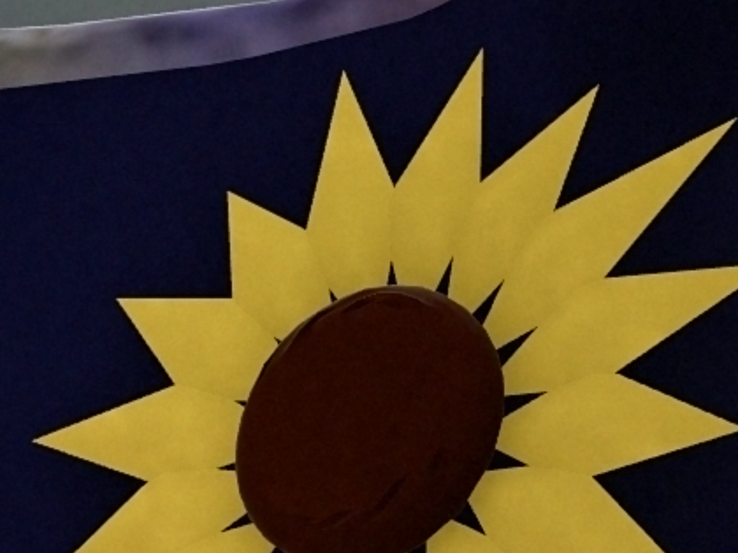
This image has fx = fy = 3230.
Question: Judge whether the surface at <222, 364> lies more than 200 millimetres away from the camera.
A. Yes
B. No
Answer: A

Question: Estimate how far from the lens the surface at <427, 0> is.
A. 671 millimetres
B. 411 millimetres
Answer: B

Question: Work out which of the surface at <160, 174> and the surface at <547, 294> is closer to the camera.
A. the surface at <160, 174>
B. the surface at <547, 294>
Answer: B

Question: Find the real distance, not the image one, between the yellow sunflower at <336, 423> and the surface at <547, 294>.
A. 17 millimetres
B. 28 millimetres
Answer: B

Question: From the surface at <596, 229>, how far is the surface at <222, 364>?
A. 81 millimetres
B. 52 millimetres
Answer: B

